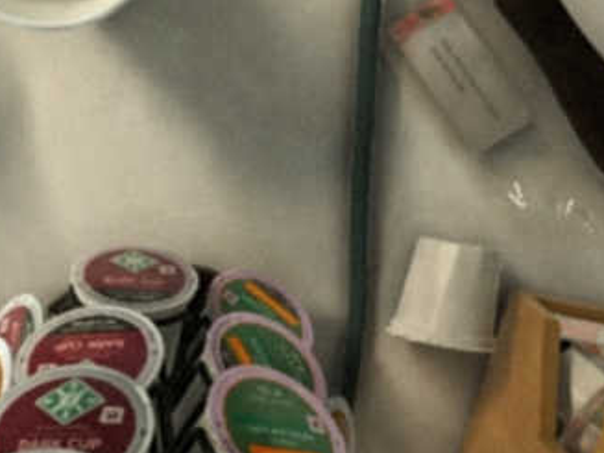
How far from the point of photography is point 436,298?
44.0 cm

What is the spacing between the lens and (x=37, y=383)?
0.282 m

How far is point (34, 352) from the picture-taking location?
32.6cm

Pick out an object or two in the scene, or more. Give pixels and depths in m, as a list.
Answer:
- black spoon (591, 78): 0.439 m

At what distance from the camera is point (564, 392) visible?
1.443 ft

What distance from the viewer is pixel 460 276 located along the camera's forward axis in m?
0.440

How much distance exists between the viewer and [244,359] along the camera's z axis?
1.162ft
